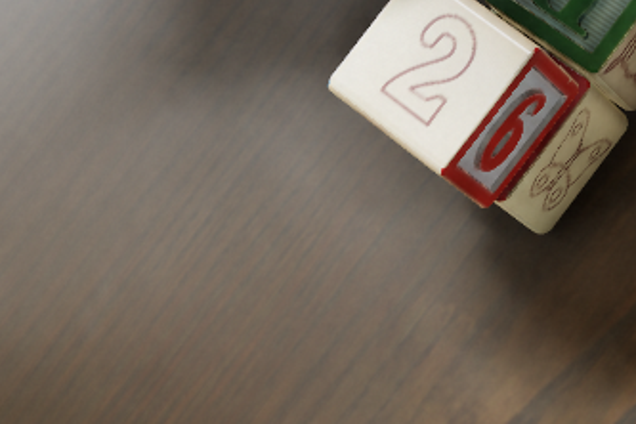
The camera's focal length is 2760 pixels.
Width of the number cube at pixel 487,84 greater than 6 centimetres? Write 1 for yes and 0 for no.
0
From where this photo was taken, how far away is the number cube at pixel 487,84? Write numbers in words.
fifty-one centimetres
